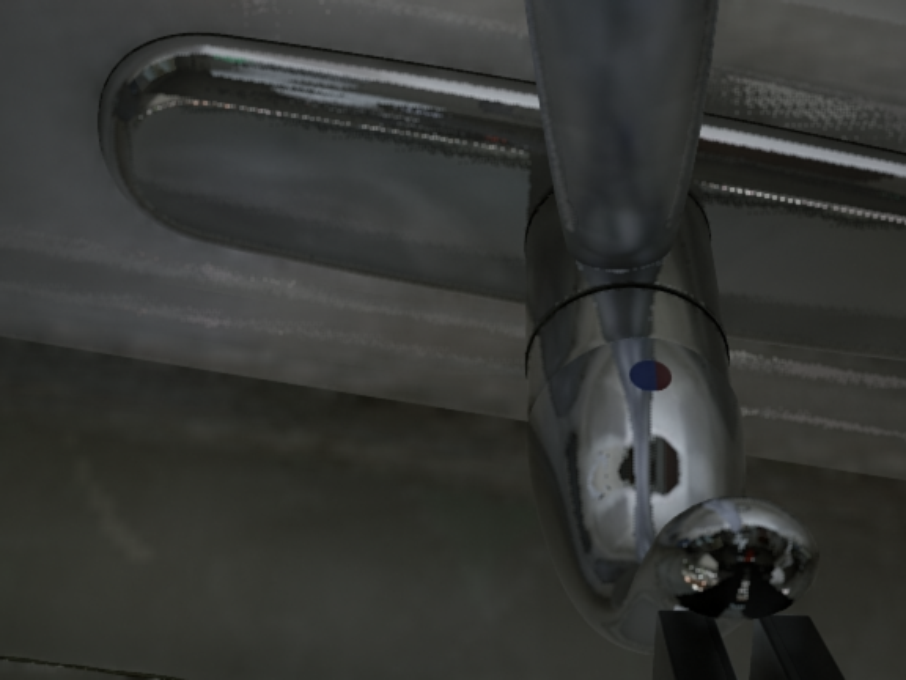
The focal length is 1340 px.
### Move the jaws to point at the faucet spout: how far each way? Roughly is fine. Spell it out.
One centimetre left / seven centimetres up.

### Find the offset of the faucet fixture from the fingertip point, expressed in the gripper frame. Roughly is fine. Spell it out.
One centimetre left / one centimetre up / eight centimetres forward.

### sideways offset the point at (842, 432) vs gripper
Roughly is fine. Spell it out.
Seven centimetres right.

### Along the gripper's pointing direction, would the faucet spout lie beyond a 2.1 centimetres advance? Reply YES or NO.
YES.

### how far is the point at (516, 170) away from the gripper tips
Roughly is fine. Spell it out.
Eighteen centimetres.

